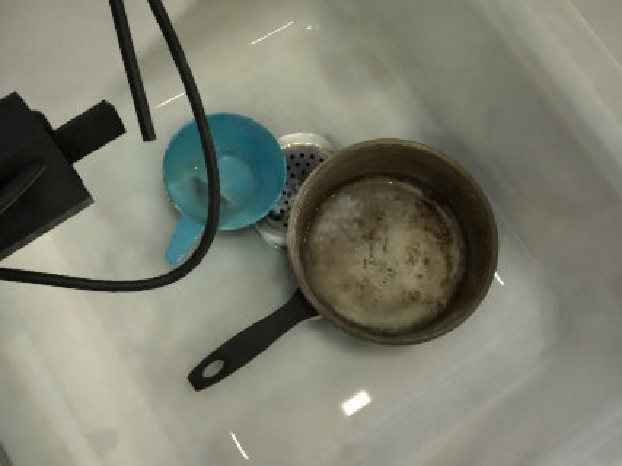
the metal saucepan at [434, 243] depth (from camera) (inches)	22.1
point [277, 28] depth (from camera) (inches)	23.4
point [152, 460] depth (from camera) (inches)	16.5
point [463, 391] depth (from camera) (inches)	20.6
